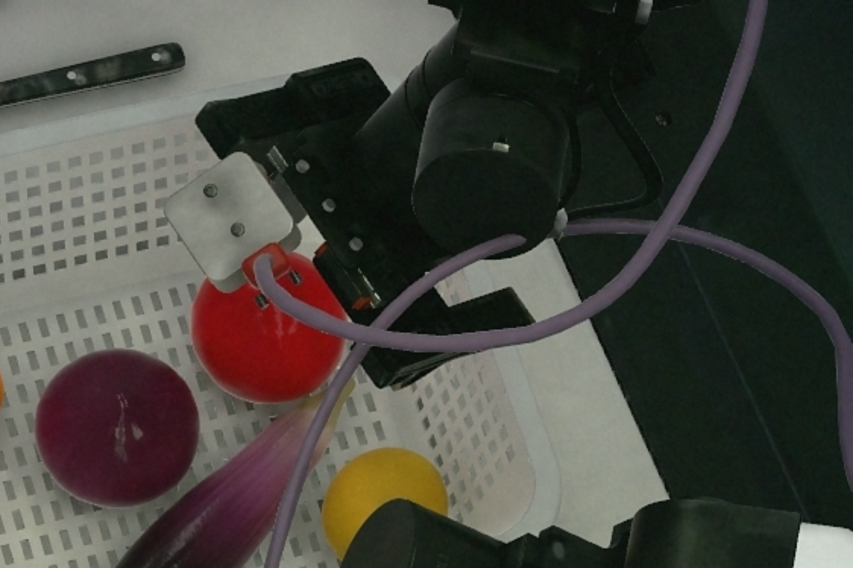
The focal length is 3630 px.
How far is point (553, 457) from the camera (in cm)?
166.8
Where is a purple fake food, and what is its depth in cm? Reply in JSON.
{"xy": [129, 397], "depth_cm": 169.9}
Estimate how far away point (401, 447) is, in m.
1.776
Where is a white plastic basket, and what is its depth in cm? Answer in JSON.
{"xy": [117, 128], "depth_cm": 172.2}
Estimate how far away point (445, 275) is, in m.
1.400
